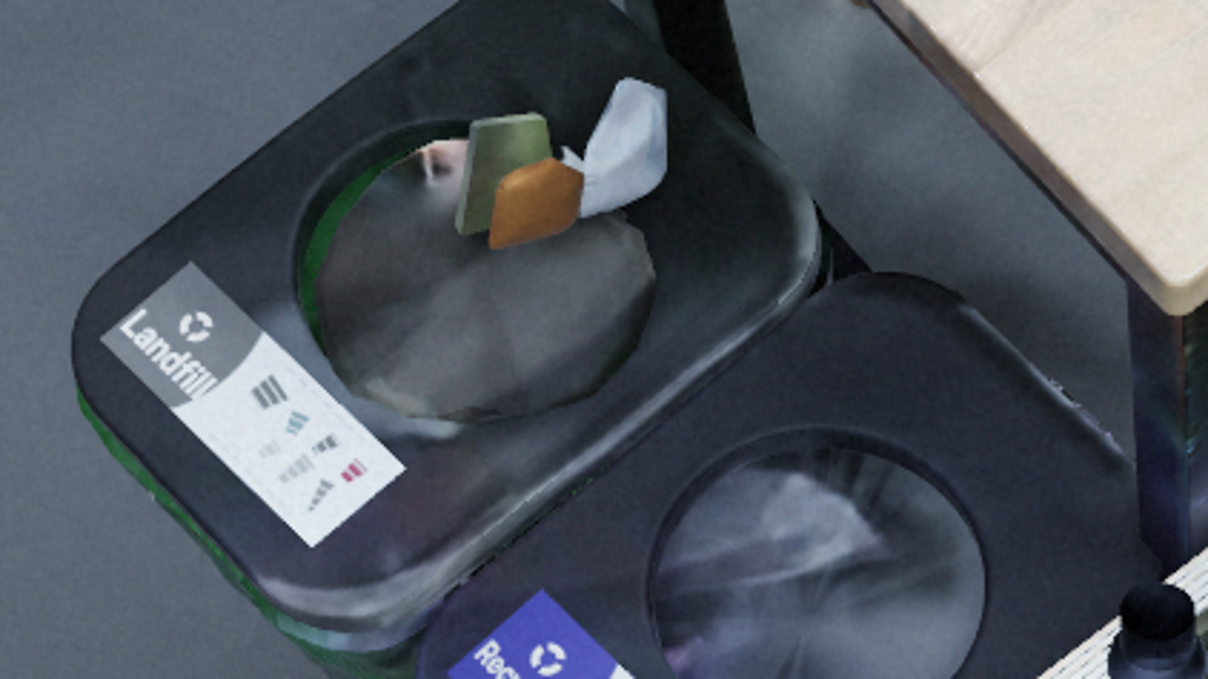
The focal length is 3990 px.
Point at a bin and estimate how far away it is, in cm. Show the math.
Location: (496, 276)
Endpoints: (468, 140), (544, 412)
Size in pixels = √((544 − 468)² + (412 − 140)²) = 282 px
True size ≈ 17.4 cm
Depth = focal length × true size ÷ size in pixels = 3990 × 17.4 ÷ 282 = 246.2 cm
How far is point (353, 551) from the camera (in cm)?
239.0
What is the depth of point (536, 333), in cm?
242.1
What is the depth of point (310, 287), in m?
2.501
